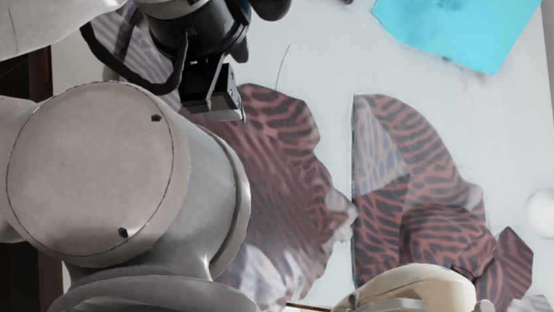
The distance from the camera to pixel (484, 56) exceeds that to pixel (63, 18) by 2.0 feet.
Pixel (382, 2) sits 8.9 feet from the camera.
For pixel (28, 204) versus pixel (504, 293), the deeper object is pixel (504, 293).
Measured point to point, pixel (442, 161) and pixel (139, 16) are 1.1 feet apart.
